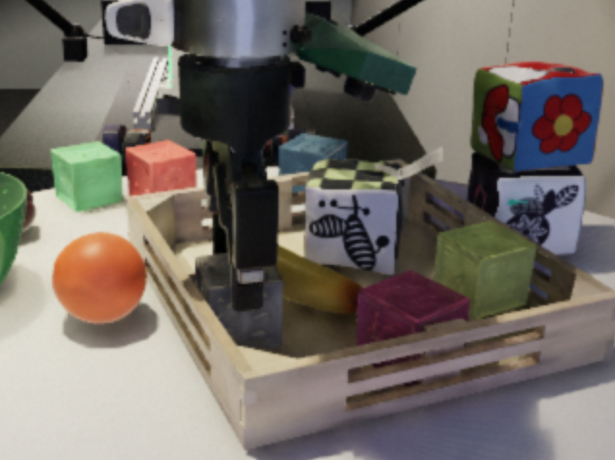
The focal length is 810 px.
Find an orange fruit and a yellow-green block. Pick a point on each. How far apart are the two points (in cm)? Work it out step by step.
Orange fruit: at (105, 292), depth ≈ 59.0 cm
Yellow-green block: at (499, 275), depth ≈ 62.3 cm
Gap across the image ≈ 29.7 cm
Depth gap = 62.3 − 59.0 = 3.3 cm
Total distance = √(gap across the image² + depth gap²) = √(29.7² + 3.3²) = 29.9 cm
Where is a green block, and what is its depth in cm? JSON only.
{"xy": [99, 176], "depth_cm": 83.0}
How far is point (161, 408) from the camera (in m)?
0.529
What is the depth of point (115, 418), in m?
0.520
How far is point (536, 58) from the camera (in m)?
2.074
